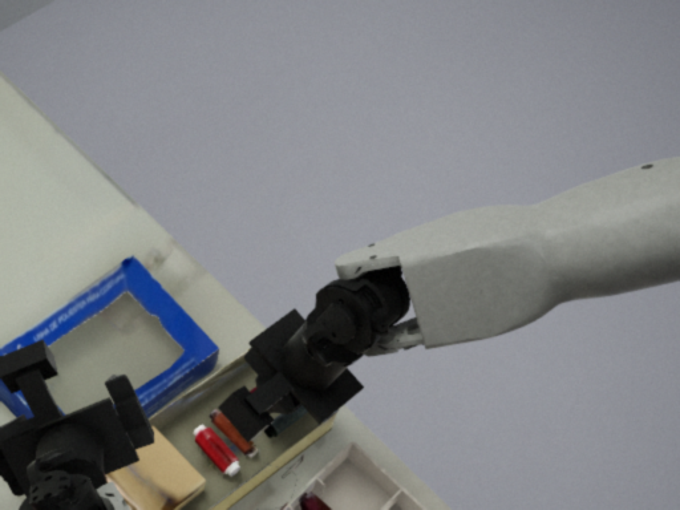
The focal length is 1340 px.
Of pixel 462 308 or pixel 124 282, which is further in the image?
pixel 124 282

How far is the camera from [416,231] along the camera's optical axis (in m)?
1.18

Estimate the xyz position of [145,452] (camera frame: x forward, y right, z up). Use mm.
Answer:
(1304, -189, -192)

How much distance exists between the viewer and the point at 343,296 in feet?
3.78

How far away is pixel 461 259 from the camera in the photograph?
1.13 m

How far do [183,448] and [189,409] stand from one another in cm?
4.3

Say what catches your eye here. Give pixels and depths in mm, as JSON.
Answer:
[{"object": "large red thread spool", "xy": [217, 454], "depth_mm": 1329}]

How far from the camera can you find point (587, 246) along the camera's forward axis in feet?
3.69

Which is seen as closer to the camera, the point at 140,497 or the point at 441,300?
the point at 441,300

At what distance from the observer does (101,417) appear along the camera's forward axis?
1.16 metres

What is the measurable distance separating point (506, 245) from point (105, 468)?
399 mm

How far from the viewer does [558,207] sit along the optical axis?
3.755 feet

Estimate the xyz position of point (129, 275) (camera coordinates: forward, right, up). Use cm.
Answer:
(140.4, -22.0, -2.2)

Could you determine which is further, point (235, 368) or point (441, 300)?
point (235, 368)

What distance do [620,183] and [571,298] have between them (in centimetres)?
10.6

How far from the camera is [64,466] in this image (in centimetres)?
109.4

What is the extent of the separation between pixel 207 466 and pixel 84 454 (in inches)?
9.86

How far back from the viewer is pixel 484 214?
46.33 inches
